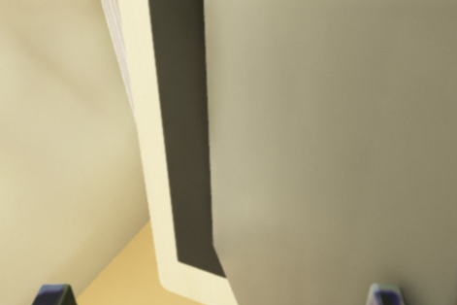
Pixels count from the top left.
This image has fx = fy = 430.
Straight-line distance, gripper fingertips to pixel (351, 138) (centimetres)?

About 5.8 cm from pixel (351, 138).

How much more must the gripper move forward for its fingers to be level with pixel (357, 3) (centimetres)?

Pixel (357, 3) is 2.5 cm ahead.

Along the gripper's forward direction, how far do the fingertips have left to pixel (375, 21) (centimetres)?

Pixel (375, 21): 1.7 cm.

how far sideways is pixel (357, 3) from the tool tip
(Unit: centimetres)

I'd say 3.8 cm to the right.

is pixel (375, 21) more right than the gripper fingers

yes

